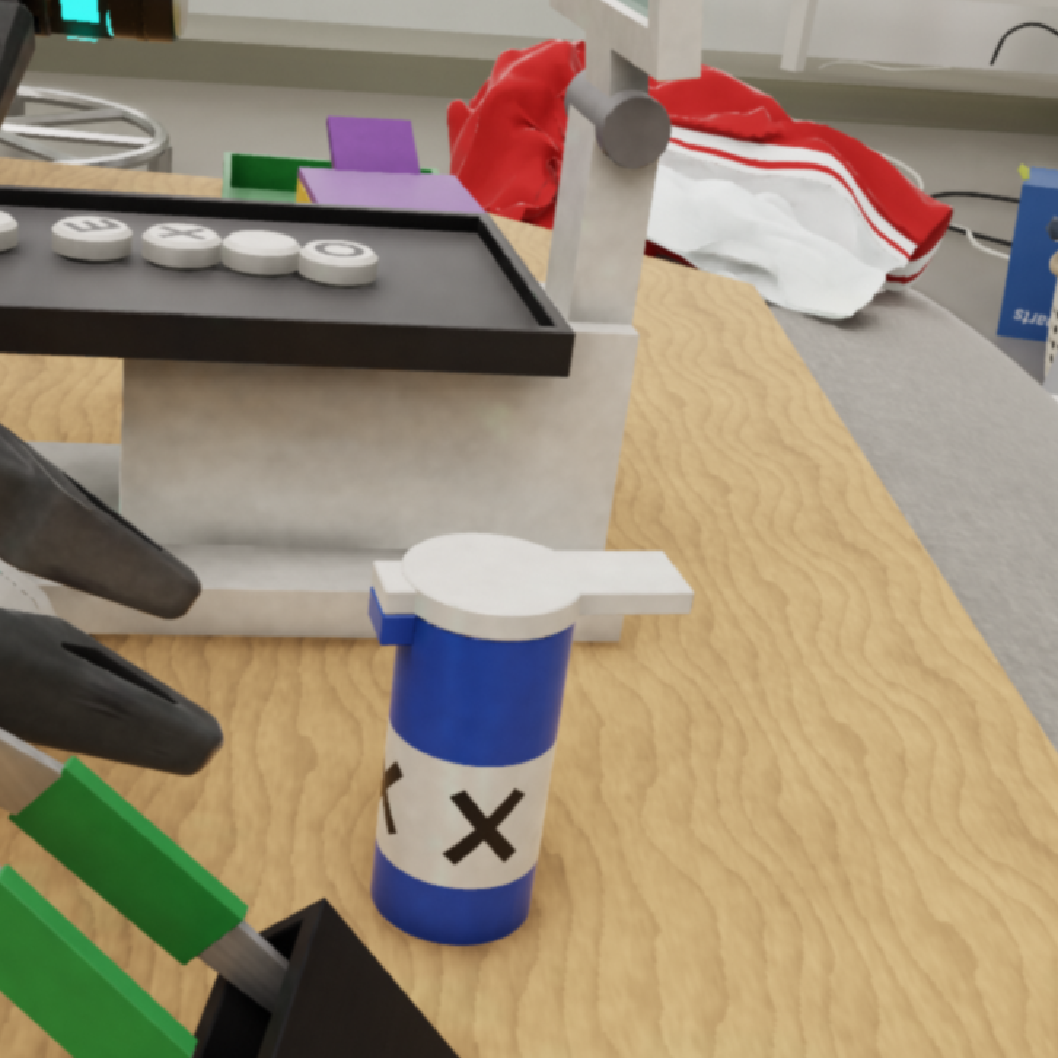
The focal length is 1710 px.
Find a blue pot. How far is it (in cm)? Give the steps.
Location: (477, 873)
Edges: (531, 542), (531, 900)
Apparent size = 900 - 542 = 358 px
Physical size ≈ 5.8 cm
Distance from the camera = focal length × physical size / apparent size = 1710 × 5.8 / 358 = 27.7 cm
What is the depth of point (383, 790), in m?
0.263
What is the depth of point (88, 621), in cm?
33.8
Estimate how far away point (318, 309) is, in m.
0.329
